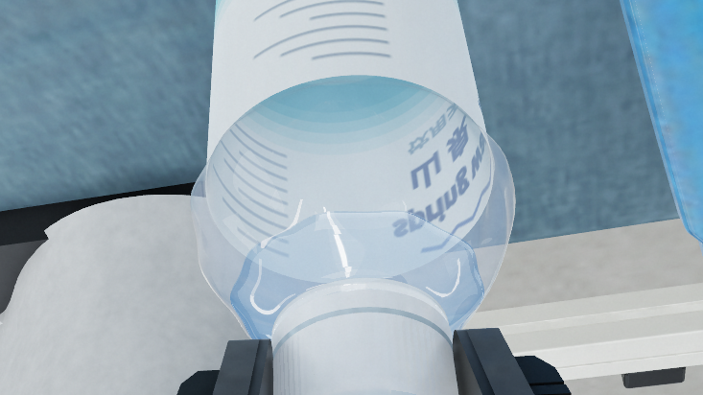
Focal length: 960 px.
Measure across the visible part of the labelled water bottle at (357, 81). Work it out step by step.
Physical span ≈ 5.1 cm
Opposite edges: (211, 85), (474, 79)
Span in pixels = √((474 - 211)² + (85 - 79)²) = 263 px
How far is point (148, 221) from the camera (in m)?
0.350
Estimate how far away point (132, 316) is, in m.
0.333
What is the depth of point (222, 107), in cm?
18.2
